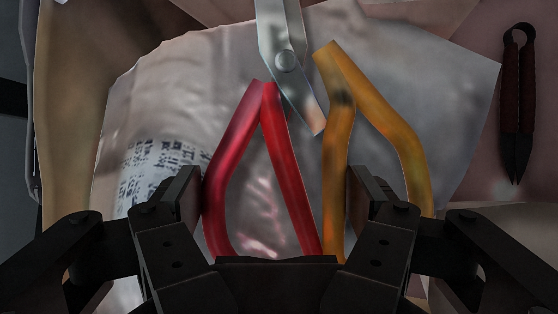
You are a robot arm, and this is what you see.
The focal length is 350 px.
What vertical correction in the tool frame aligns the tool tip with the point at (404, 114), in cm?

up: 2.4

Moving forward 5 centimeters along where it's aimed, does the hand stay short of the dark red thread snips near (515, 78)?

yes

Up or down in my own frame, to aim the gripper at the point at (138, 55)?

up

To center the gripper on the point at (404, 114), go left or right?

right

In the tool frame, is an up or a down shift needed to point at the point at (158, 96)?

up

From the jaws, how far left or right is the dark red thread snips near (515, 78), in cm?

right: 15.4

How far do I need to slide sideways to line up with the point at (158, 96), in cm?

left: 6.1

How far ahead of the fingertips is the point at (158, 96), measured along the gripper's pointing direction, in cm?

4.7

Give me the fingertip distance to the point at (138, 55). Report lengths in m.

0.173

